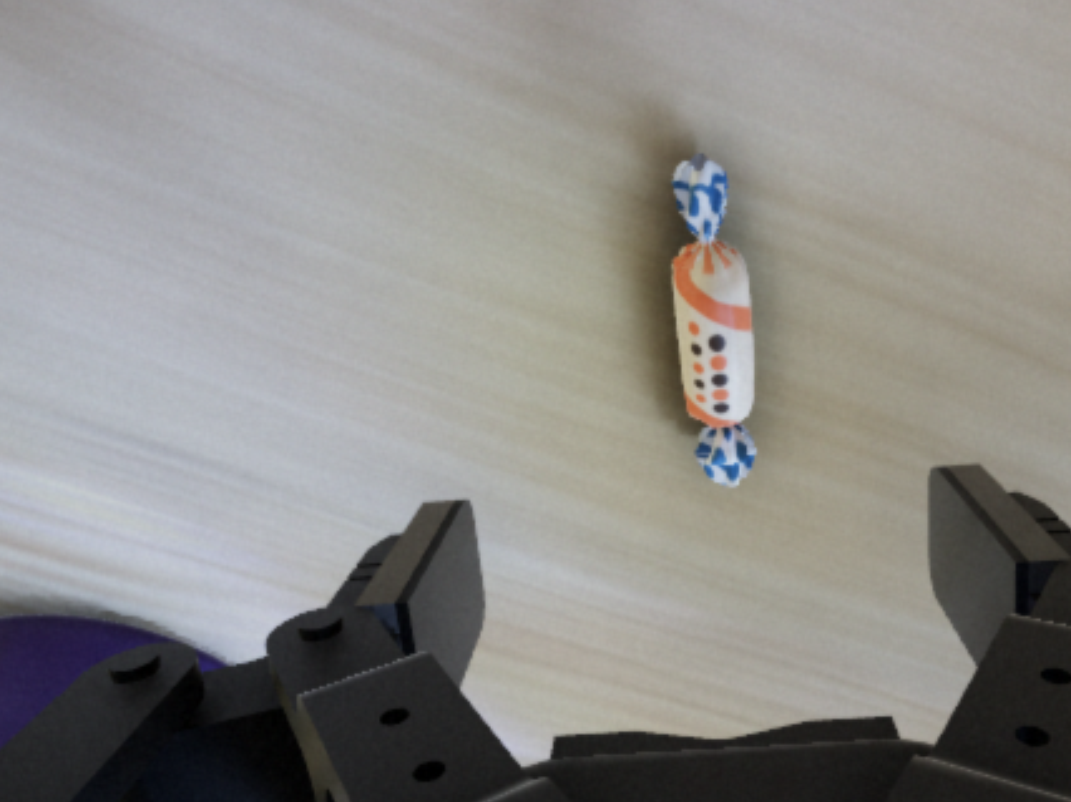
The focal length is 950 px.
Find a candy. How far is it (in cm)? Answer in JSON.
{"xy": [720, 272], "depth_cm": 17.2}
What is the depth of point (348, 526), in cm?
22.6
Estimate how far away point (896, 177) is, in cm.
17.7
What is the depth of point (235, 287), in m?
0.19
